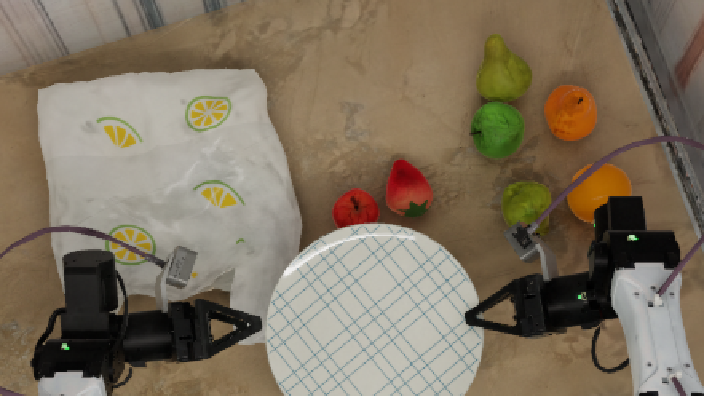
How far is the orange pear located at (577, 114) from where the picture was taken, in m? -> 1.53
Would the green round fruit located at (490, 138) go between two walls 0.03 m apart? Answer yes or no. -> No.
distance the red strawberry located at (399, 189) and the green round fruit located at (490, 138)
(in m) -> 0.13
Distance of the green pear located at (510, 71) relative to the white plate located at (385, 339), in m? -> 0.41
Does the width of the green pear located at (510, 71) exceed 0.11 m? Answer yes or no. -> No.
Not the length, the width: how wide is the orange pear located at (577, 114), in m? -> 0.07
